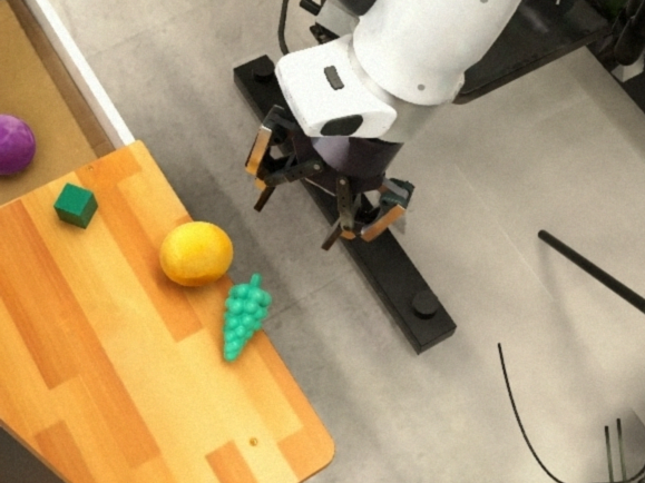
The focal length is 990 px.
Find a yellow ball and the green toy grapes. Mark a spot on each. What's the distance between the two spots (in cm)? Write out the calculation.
Yellow ball: at (201, 247), depth ≈ 92.2 cm
Green toy grapes: at (237, 316), depth ≈ 92.4 cm
Gap across the image ≈ 7.3 cm
Depth gap = 92.4 − 92.2 = 0.2 cm
Total distance = √(gap across the image² + depth gap²) = √(7.3² + 0.2²) = 7.3 cm
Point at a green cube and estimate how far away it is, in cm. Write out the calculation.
Location: (77, 208)
Opposite edges: (58, 196), (93, 214)
Size in the image = √((93 − 58)² + (214 − 196)²) = 39 px
True size ≈ 3.9 cm
Distance = focal length × true size / size in the image = 990 × 3.9 / 39 = 99.0 cm
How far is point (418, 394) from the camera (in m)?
1.532
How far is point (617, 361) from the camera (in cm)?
158.0
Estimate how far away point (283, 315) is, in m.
1.580
